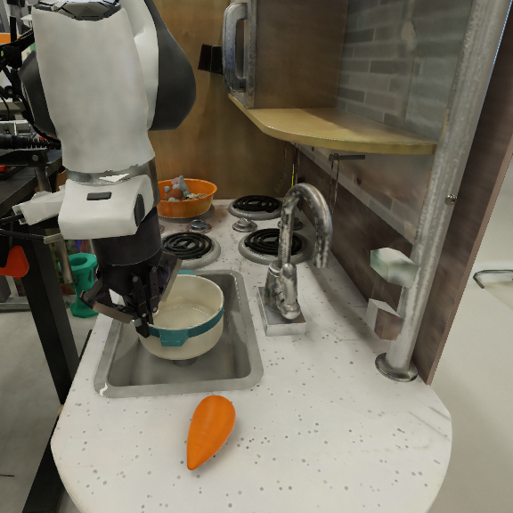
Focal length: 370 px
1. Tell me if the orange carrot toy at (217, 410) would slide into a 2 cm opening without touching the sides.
no
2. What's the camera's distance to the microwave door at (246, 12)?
50.9 cm
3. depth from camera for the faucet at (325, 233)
36.9 cm
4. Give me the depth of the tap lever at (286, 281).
42.4 cm
